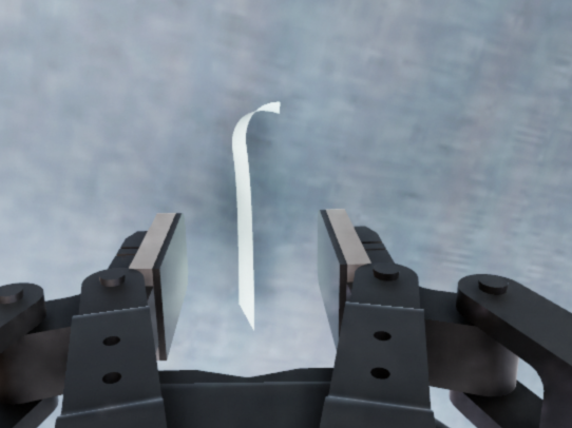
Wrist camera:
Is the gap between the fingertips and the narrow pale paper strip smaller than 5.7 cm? Yes.
